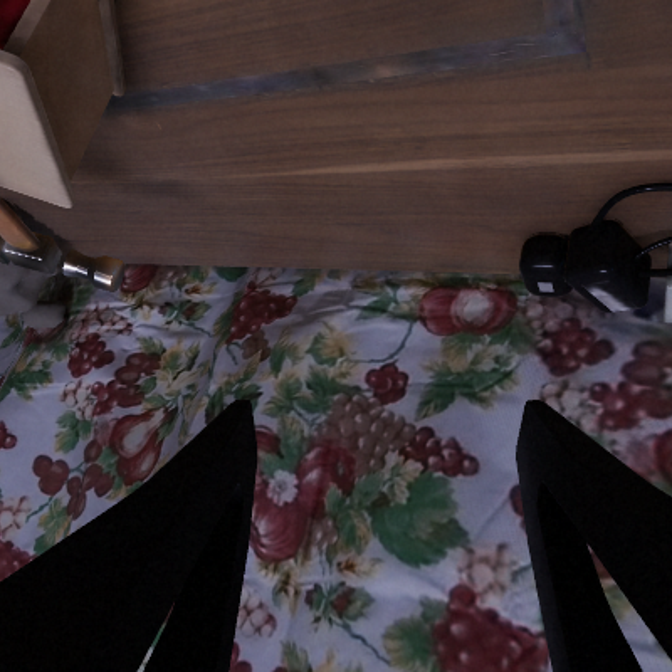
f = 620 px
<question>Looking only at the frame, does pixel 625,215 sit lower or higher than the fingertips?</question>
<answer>higher</answer>
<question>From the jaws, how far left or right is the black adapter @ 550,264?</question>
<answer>15cm to the right</answer>
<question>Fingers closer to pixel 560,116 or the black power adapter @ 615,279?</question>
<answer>pixel 560,116</answer>
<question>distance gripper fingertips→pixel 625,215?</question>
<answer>approx. 44cm</answer>
